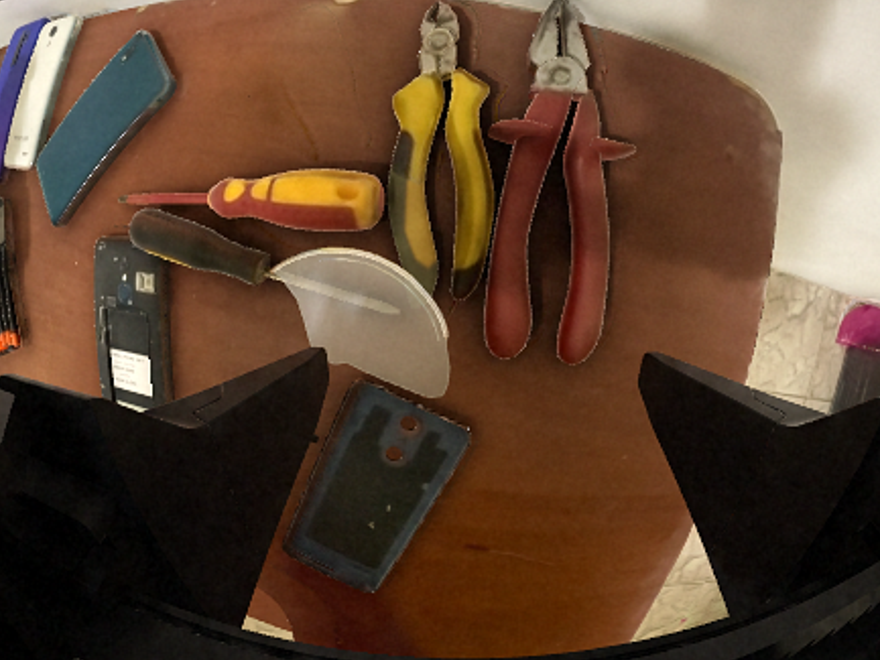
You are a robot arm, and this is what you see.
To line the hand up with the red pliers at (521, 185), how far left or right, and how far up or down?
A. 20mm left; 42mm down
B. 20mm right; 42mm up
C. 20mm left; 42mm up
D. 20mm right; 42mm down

B.

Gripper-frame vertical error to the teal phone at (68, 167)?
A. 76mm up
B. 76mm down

A.

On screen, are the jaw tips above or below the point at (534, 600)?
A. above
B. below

A.

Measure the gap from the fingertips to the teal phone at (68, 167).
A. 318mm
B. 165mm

A.

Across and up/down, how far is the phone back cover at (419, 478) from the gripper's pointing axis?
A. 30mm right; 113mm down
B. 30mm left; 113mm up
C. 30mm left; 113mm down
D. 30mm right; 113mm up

C.

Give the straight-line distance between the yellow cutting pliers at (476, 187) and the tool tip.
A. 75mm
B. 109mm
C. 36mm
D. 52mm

B.

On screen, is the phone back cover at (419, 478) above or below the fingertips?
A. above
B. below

B.

